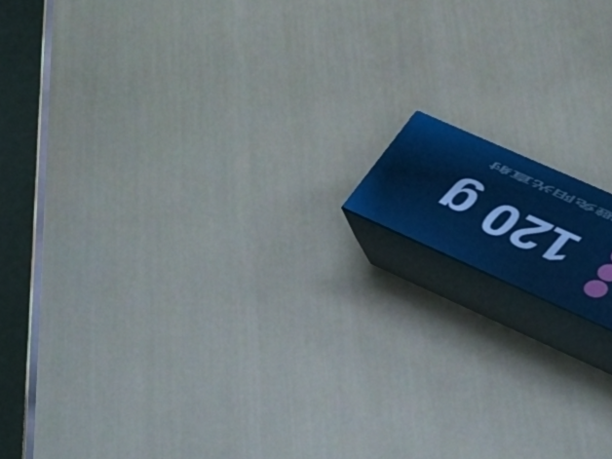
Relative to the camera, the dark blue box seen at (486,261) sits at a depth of 705 mm.
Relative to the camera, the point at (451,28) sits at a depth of 825 mm.
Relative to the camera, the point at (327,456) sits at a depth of 697 mm.
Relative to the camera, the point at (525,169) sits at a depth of 732 mm.
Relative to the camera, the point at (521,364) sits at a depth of 720 mm.
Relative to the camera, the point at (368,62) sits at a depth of 814 mm.
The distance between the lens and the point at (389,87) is 806 mm.
